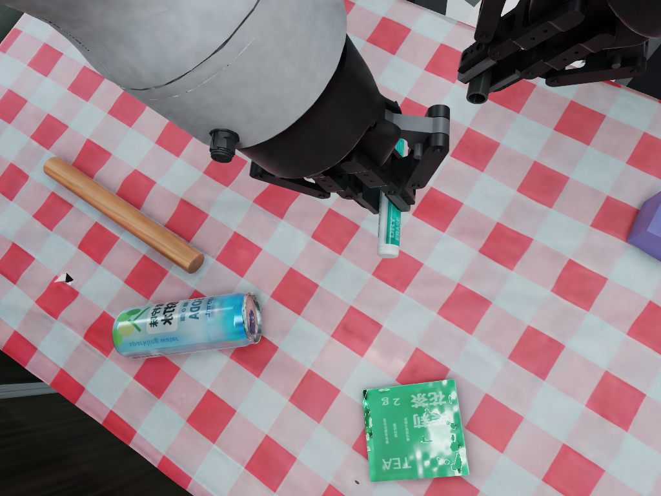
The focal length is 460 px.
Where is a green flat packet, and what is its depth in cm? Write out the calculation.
Pixel: (417, 431)
Edges: (366, 437), (462, 426)
Apparent span = sqrt((462 - 366)^2 + (437 - 426)^2) = 97 px
Actual span: about 9.5 cm
Depth = focal length * actual span / apparent span = 460 * 9.5 / 97 = 45.1 cm
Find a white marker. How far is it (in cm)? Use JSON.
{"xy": [386, 244], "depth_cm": 32.9}
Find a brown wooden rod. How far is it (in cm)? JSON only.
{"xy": [183, 256], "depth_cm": 51.9}
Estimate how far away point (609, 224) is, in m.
0.47
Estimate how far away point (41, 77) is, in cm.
64.1
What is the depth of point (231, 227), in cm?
54.4
